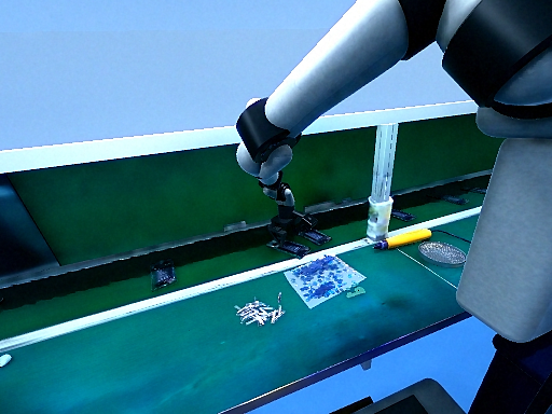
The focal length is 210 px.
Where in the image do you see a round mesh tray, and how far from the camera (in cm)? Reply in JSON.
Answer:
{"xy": [456, 257], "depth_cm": 63.8}

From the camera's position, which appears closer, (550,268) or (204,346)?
(550,268)

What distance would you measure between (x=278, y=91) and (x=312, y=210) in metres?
0.81

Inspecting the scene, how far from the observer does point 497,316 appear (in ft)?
0.98

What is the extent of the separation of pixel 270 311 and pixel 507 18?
0.58m

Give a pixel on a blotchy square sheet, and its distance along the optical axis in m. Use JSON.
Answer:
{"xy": [325, 272], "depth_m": 0.641}

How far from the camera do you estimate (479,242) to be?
0.30 meters

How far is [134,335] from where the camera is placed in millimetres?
506

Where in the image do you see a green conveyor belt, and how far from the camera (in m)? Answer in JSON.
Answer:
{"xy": [97, 284], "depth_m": 0.693}

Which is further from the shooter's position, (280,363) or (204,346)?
(204,346)

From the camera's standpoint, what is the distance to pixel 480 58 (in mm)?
175

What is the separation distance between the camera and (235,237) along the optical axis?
888mm

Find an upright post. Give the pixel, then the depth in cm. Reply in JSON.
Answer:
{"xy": [384, 141], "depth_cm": 63.1}

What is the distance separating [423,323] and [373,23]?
55.8 centimetres

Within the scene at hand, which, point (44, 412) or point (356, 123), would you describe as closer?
point (44, 412)

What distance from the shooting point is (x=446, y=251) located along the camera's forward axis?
0.67 meters

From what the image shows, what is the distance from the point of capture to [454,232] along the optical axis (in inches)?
30.51

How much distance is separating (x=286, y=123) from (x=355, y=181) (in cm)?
90.6

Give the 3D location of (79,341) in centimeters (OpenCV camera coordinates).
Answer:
(-47.7, 32.5, 50.7)

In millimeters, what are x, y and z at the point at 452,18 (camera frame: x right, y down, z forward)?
(161, -172, 191)

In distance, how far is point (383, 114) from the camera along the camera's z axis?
2.059ft
